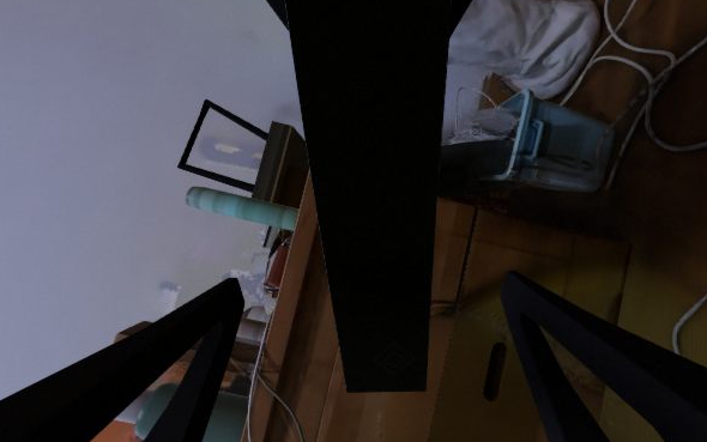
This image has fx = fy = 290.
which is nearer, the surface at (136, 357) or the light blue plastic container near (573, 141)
The surface at (136, 357)

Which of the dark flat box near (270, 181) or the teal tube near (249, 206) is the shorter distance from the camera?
The teal tube

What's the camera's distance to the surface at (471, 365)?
About 15.4 in

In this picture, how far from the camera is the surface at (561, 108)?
About 16.5 in

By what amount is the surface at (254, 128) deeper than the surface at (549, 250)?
About 9.7 in

